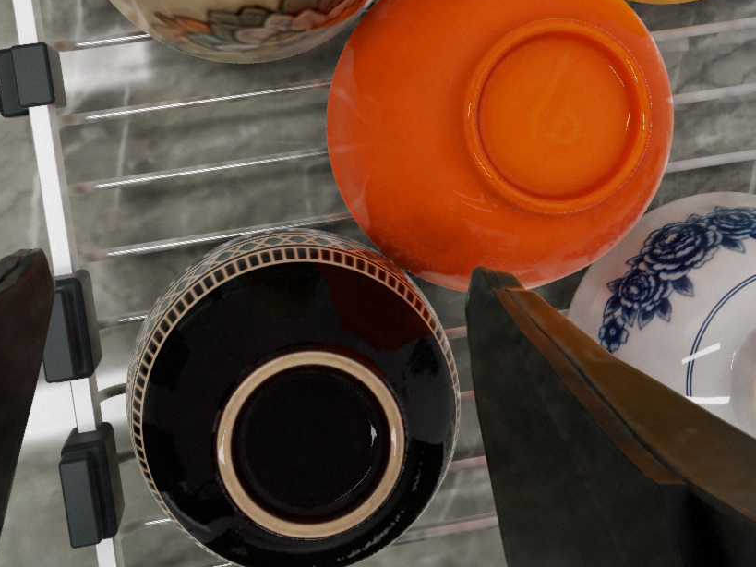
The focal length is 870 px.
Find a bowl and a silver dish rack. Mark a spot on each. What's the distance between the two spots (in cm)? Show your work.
Bowl: pixel (464, 54), depth: about 24.9 cm
Silver dish rack: pixel (17, 95), depth: about 26.2 cm
Gap in the image plane: about 13.3 cm
Depth gap = 26.2 - 24.9 = 1.3 cm
Total distance = sqrt(gap in the image plane^2 + depth gap^2) = sqrt(13.3^2 + 1.3^2) = 13.4 cm
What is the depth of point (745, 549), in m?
0.07
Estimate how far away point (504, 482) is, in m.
0.13
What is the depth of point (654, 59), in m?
0.26
